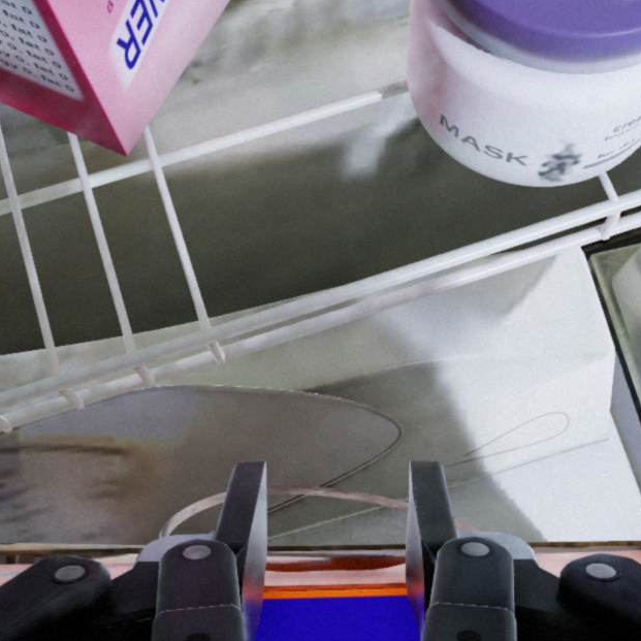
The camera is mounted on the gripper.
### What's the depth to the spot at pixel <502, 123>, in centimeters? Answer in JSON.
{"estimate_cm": 30.7}

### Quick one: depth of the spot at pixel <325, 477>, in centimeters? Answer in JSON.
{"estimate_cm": 57.9}

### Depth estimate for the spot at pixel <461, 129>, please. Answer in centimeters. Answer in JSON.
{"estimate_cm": 32.4}

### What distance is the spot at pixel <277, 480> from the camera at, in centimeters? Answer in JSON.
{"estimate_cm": 57.1}

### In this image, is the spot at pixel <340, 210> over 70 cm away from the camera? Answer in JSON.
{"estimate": true}

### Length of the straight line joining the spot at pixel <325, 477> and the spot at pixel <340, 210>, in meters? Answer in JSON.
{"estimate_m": 0.570}

